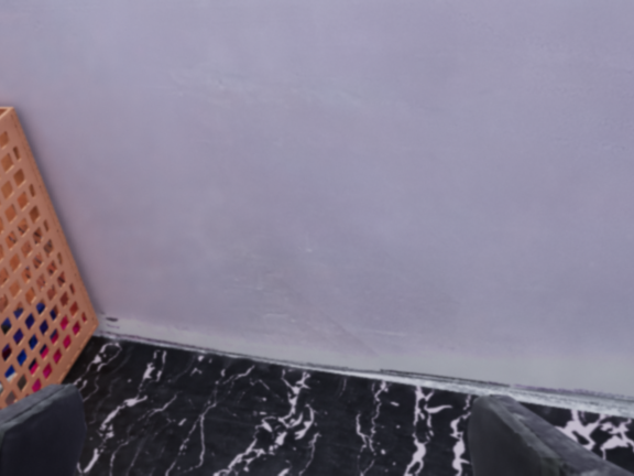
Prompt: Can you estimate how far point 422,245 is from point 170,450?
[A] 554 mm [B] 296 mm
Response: B

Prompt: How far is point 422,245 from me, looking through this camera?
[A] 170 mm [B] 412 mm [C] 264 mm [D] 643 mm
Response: D

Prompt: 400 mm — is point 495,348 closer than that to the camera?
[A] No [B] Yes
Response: A

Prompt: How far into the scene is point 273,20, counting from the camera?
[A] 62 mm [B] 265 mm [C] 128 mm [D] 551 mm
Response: D

